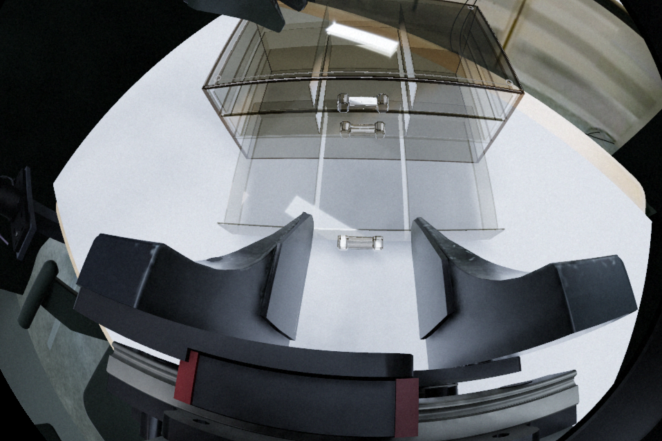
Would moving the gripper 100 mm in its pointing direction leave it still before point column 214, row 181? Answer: No
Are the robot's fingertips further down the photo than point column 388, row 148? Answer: Yes
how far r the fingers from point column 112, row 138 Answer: Approximately 406 mm
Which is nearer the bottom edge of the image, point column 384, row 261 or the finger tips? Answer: Point column 384, row 261
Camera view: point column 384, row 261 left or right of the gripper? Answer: Right
